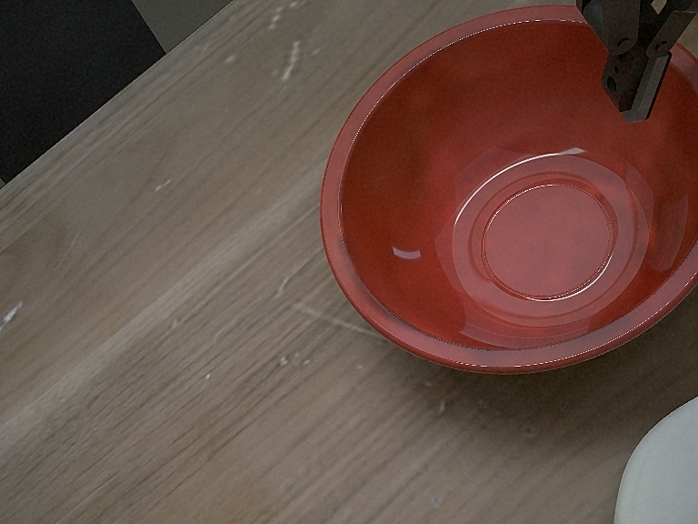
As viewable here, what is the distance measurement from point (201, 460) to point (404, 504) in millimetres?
91

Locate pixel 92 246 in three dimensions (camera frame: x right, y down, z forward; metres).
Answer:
(-0.117, -0.007, 0.769)

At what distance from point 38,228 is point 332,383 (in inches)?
6.82

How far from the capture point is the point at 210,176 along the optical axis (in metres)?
0.768

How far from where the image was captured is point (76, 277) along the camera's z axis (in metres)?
0.763

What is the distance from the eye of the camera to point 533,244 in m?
0.699

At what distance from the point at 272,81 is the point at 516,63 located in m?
0.131

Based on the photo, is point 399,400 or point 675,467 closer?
point 675,467

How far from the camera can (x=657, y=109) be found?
0.685m

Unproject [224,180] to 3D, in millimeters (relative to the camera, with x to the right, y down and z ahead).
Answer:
(-56, -37, 765)

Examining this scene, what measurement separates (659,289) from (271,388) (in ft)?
0.579

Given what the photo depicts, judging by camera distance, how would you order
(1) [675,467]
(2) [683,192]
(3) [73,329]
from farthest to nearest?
(3) [73,329] > (2) [683,192] > (1) [675,467]

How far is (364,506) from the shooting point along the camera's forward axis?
66.8cm

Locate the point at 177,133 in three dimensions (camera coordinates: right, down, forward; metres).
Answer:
(-0.079, -0.060, 0.786)

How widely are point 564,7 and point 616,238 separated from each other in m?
0.096

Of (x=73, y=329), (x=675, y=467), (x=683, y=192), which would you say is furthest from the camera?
(x=73, y=329)

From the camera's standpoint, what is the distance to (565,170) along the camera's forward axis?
711mm

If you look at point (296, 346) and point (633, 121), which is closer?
point (633, 121)

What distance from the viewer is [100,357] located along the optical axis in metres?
0.738

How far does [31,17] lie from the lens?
106.2 cm

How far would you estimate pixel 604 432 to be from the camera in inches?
25.72

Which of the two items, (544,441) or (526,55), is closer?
(544,441)

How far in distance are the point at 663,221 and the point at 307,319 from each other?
154 millimetres
